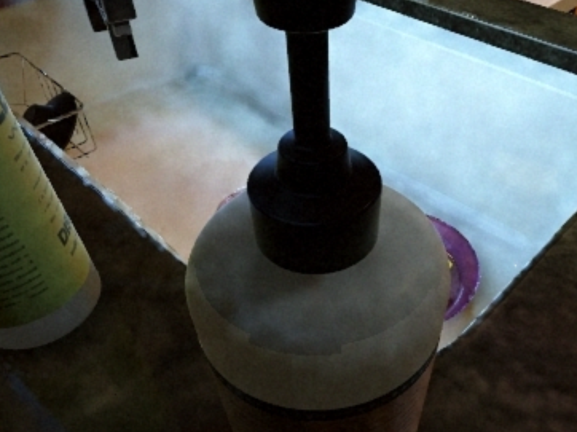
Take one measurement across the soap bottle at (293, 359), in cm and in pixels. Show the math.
Actual span ≈ 5.5 cm
Endpoints: (207, 363), (436, 355)
Span in the image = √((436 - 207)² + (363 - 355)²) = 229 px
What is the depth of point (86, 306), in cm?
25.2
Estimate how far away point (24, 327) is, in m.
0.23
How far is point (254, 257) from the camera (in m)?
0.11
